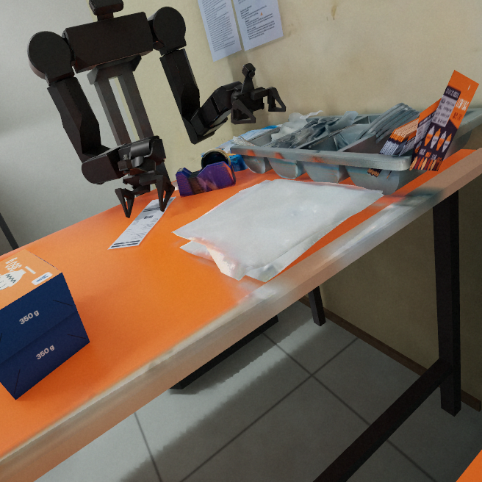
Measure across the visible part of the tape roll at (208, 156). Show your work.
Real size ≈ 7.4 cm
Edge pixels: (201, 159), (228, 156)
Apparent size = √((228 − 201)² + (159 − 156)²) = 27 px
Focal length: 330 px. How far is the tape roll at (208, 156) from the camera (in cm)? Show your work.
Distance = focal length × real size ÷ apparent size = 330 × 7.4 ÷ 27 = 90.4 cm
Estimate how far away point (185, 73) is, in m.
1.177
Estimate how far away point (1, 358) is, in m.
0.393
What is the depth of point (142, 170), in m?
0.835
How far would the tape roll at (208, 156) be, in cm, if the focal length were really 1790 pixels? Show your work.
Distance = focal length × real size ÷ apparent size = 1790 × 7.4 ÷ 27 = 490.6 cm
